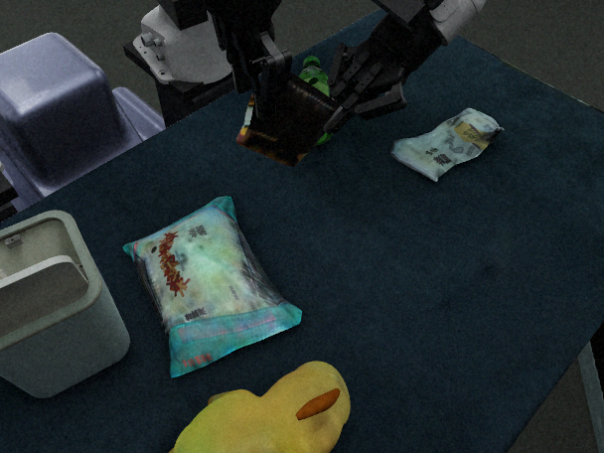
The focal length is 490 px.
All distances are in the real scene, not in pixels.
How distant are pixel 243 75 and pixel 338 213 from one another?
0.302 metres

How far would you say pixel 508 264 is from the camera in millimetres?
737

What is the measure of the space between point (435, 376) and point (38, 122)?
0.786 meters

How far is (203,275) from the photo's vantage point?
64.6 cm

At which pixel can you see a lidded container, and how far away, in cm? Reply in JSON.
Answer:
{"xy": [30, 316], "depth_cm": 48.6}

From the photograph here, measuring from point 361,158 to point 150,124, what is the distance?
2.448 feet

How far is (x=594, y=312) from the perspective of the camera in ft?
2.293

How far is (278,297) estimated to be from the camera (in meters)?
0.652

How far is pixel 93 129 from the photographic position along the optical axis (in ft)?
3.192

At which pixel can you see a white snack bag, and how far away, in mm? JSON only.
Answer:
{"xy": [433, 153], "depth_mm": 838}

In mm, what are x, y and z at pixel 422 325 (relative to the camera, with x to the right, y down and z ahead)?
(161, 132, 674)

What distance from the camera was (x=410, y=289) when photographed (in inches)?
27.73

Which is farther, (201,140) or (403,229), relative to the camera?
(201,140)

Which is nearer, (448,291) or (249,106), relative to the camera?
(249,106)

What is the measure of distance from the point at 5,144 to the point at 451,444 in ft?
3.035

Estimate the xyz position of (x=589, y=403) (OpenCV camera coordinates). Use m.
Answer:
(0.748, 0.461, 1.338)

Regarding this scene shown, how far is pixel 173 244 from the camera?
2.208ft

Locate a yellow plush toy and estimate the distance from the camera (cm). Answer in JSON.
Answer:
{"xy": [289, 426], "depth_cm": 50.3}

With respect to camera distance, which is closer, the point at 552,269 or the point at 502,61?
the point at 552,269

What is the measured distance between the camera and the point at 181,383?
610 mm
